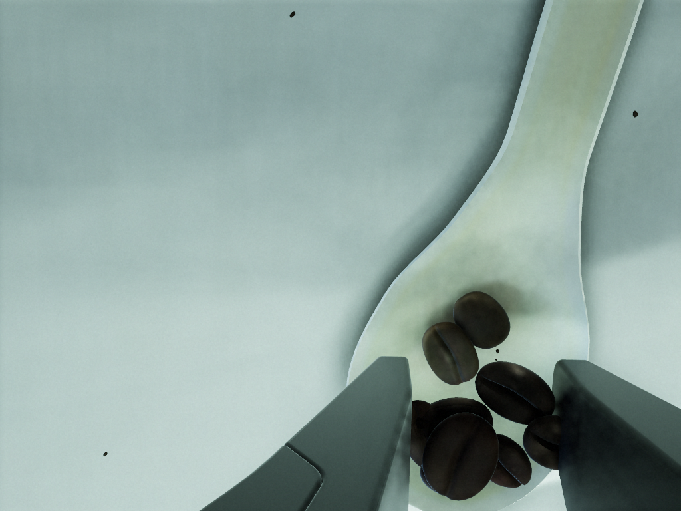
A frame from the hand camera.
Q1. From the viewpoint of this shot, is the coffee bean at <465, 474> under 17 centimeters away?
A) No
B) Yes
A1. B

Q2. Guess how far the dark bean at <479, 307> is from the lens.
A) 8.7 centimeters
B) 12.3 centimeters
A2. B

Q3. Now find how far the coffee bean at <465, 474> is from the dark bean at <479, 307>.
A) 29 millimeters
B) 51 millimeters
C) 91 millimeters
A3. A

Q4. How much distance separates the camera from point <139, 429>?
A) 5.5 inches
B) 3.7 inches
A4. A

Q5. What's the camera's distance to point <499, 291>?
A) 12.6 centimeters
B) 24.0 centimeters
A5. A

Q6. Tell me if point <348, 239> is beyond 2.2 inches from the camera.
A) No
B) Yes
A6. B

